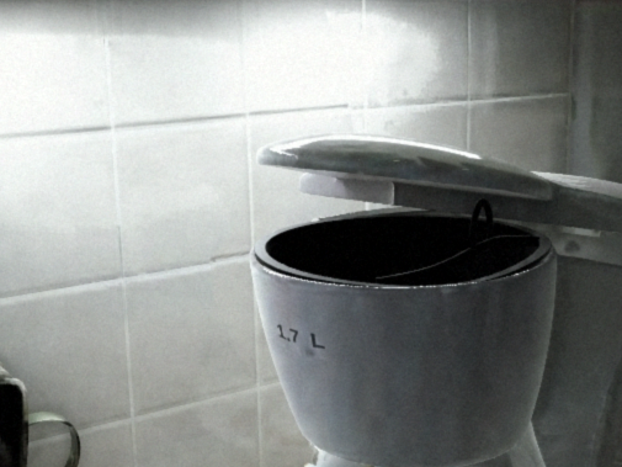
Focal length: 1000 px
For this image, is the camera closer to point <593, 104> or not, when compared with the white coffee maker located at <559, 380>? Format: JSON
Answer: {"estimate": false}
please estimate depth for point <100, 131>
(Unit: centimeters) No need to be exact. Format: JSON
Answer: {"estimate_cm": 73}
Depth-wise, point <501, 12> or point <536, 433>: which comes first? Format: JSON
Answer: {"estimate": "point <536, 433>"}
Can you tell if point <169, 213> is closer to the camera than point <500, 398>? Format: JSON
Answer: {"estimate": false}
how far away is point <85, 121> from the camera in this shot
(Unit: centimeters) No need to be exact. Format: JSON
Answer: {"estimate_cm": 72}
